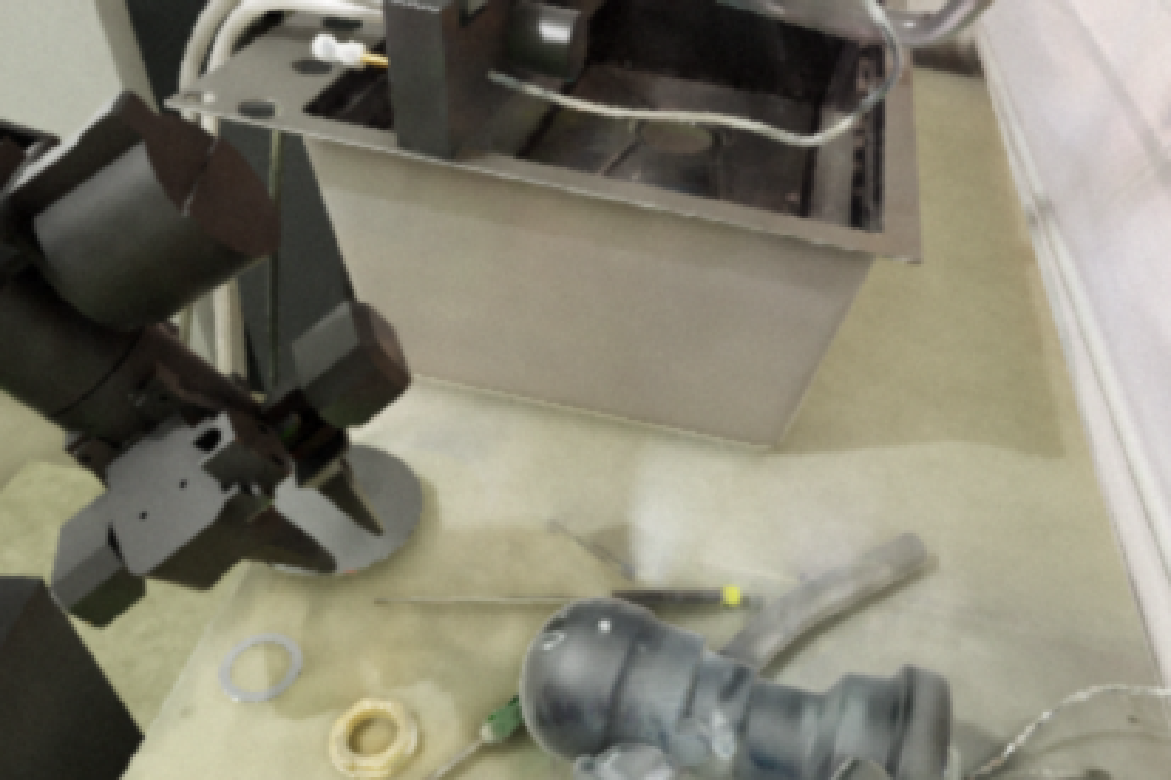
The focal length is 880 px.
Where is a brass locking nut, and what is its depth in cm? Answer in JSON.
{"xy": [406, 741], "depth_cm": 47.4}
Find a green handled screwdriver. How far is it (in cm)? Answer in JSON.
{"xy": [500, 721], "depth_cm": 48.3}
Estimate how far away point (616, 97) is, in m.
1.089
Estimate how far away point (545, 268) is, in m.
0.579
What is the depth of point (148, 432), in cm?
35.5
